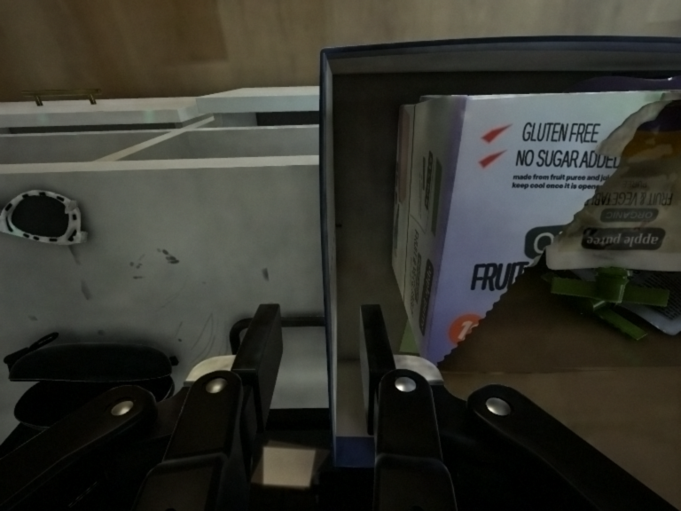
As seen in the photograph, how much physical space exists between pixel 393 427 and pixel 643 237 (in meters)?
0.22

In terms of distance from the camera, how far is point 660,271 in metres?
0.23

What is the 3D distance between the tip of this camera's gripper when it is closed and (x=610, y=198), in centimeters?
18.8

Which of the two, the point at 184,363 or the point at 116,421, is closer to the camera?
the point at 116,421

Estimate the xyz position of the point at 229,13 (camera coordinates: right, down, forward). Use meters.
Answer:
(-0.237, -0.515, 0.683)

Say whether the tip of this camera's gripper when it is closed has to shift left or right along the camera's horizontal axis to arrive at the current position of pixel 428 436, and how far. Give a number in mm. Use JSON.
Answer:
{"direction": "right", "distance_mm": 23}

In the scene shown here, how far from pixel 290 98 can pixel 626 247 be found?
0.41 meters

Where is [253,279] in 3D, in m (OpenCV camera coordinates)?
(-0.086, 0.024, 0.316)

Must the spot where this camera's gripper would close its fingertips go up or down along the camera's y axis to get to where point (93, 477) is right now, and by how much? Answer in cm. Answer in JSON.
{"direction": "down", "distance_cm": 2.2}

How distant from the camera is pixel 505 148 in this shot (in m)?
0.12

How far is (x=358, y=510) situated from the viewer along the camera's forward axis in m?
0.27

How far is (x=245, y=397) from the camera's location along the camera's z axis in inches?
3.03

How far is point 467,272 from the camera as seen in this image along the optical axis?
14.4 centimetres

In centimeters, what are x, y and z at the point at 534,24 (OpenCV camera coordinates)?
(41.7, -49.8, 69.1)

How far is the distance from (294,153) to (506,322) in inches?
13.61

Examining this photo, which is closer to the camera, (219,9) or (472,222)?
(472,222)

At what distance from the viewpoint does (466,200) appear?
129 millimetres

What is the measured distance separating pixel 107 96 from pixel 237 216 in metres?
0.75

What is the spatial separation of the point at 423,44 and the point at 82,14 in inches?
36.05

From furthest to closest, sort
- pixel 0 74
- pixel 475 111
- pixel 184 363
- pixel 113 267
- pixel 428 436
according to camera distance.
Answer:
pixel 0 74
pixel 184 363
pixel 113 267
pixel 475 111
pixel 428 436

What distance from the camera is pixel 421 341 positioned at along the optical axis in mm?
180

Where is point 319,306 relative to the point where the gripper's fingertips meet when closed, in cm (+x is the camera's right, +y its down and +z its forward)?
(-1.5, 2.7, 21.4)

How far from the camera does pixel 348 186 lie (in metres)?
0.26

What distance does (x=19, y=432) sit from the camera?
13.49 inches

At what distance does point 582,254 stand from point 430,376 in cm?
18.0

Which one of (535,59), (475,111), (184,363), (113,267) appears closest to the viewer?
(475,111)

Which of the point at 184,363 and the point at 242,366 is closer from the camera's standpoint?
the point at 242,366
